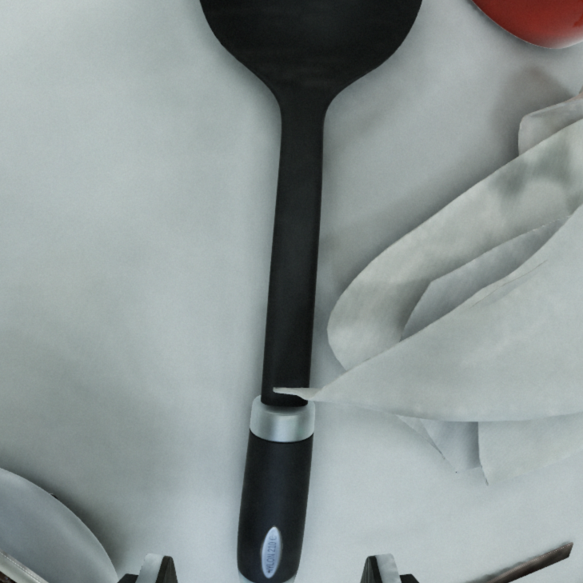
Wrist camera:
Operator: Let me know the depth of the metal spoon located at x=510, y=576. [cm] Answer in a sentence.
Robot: Seen from the camera, the metal spoon located at x=510, y=576 lies at a depth of 18.6 cm.
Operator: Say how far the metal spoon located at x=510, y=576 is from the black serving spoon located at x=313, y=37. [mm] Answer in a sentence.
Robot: The distance separating the metal spoon located at x=510, y=576 and the black serving spoon located at x=313, y=37 is roughly 301 mm.
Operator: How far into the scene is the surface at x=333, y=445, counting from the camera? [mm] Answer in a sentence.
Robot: In this image, the depth of the surface at x=333, y=445 is roughly 162 mm.
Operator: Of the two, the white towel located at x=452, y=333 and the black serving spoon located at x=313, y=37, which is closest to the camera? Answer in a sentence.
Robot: Comparing the white towel located at x=452, y=333 with the black serving spoon located at x=313, y=37, the nearer to the camera is the white towel.
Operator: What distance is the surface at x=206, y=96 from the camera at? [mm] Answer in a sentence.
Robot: The z-distance from the camera to the surface at x=206, y=96 is 132 mm.
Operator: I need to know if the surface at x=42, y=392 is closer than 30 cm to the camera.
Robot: yes
